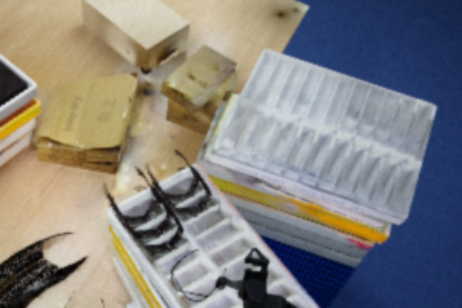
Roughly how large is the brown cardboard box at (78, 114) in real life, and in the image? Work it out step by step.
Real size: about 32.0 cm
Opposite edges: (48, 107), (126, 126)
Apparent size = sqrt((126 - 48)^2 + (126 - 107)^2) = 80 px
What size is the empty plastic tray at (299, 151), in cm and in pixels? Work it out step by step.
Real size: about 69.3 cm
Opposite edges: (235, 104), (421, 166)
Apparent size = sqrt((421 - 235)^2 + (166 - 104)^2) = 196 px
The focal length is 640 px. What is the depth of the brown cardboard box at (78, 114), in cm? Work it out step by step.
Distance = focal length * real size / apparent size = 640 * 32.0 / 80 = 256.0 cm
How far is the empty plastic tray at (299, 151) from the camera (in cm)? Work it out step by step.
Distance = focal length * real size / apparent size = 640 * 69.3 / 196 = 226.3 cm
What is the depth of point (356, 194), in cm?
216.7
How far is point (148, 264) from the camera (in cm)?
193.5
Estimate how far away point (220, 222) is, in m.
2.080
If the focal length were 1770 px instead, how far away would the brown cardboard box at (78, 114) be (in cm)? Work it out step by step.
Distance = focal length * real size / apparent size = 1770 * 32.0 / 80 = 708.0 cm
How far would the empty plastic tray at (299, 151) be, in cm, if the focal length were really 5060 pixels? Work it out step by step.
Distance = focal length * real size / apparent size = 5060 * 69.3 / 196 = 1789.1 cm
